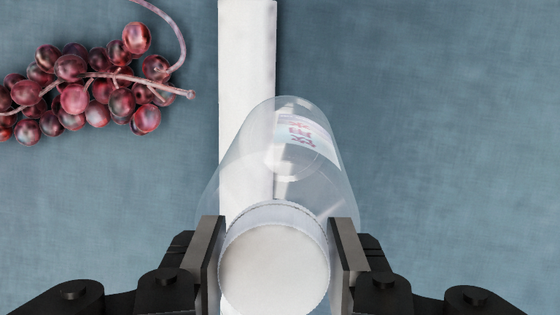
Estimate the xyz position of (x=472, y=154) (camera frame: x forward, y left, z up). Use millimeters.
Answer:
(381, -144, 2)

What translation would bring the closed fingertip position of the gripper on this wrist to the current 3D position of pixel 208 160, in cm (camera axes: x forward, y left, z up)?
(23.2, 5.3, 2.7)

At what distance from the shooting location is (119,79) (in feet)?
1.14

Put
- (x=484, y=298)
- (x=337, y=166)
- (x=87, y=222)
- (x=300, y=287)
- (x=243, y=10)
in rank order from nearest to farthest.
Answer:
(x=484, y=298)
(x=300, y=287)
(x=337, y=166)
(x=243, y=10)
(x=87, y=222)

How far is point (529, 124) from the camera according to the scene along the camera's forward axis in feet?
1.23

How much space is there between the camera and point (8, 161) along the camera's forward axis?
0.38 metres

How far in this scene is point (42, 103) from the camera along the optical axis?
1.172ft

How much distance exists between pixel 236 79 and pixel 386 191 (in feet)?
0.48

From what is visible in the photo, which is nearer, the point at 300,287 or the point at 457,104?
the point at 300,287

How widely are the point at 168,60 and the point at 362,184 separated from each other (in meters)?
0.17

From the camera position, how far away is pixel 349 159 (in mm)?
382

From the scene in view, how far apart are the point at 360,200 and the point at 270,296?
0.26 m

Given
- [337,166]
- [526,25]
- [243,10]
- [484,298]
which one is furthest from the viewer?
[526,25]

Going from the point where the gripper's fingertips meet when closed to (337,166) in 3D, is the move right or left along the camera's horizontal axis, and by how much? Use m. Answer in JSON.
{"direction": "right", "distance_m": 0.021}

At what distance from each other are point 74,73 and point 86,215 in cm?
12.0

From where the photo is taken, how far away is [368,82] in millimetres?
367

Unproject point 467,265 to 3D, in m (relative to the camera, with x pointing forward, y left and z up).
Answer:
(0.405, -0.150, -0.086)

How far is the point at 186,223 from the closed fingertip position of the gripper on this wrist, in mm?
257

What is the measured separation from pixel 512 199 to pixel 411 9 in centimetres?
16.5

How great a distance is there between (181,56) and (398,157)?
0.17 m

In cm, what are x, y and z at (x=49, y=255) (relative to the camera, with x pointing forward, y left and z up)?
(40.4, 18.4, -7.8)

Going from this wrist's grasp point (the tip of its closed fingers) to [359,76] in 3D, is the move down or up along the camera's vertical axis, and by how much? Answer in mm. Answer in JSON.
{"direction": "up", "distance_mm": 88}

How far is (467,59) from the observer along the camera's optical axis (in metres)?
0.36

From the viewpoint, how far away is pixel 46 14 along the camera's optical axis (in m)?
0.35

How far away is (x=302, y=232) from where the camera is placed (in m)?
0.14

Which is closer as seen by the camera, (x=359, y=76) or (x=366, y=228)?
(x=359, y=76)
